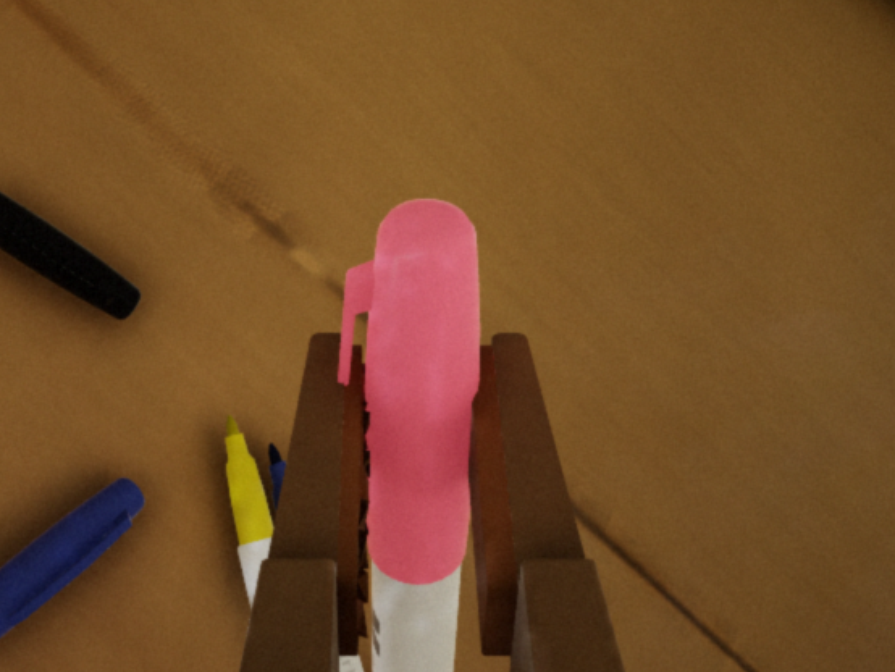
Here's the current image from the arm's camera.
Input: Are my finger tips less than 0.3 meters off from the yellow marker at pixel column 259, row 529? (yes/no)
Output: Yes
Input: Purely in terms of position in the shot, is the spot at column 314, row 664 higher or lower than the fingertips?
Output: Lower
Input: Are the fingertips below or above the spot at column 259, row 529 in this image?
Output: Above
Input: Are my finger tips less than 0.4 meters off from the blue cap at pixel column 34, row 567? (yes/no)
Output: Yes
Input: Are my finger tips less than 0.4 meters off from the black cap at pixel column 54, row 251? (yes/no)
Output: Yes
